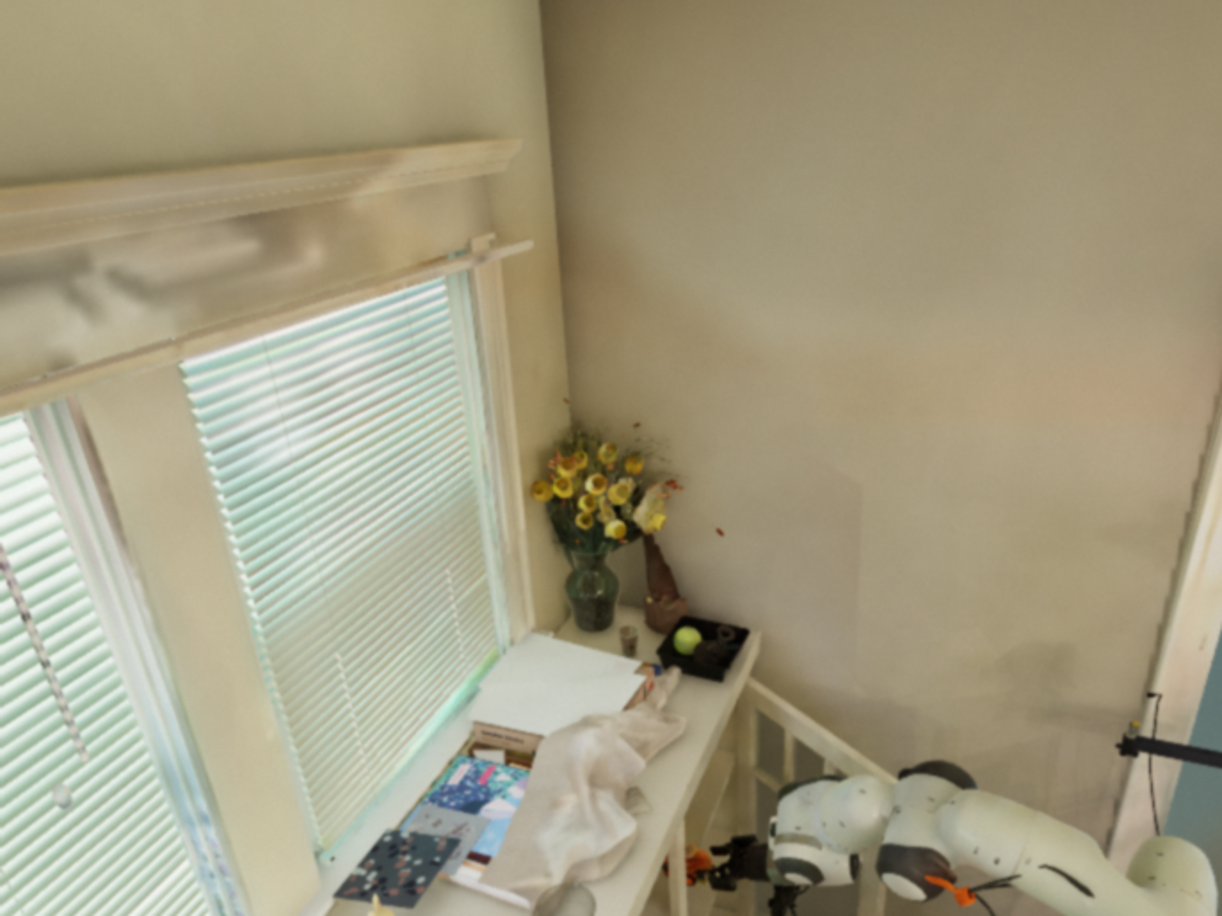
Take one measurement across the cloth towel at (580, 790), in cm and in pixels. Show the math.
Real size ≈ 19.4 cm
Endpoints: (532, 769), (629, 813)
Size in pixels = √((629 - 532)² + (813 - 769)²) = 107 px
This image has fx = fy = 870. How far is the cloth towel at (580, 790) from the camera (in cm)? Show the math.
Depth = focal length · real size / size in pixels = 870 · 19.4 / 107 = 157.7 cm
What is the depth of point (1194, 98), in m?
1.400
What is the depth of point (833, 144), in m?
1.592
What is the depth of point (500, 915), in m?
1.386
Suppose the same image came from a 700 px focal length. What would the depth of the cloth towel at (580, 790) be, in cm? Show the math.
Depth = focal length · real size / size in pixels = 700 · 19.4 / 107 = 126.9 cm
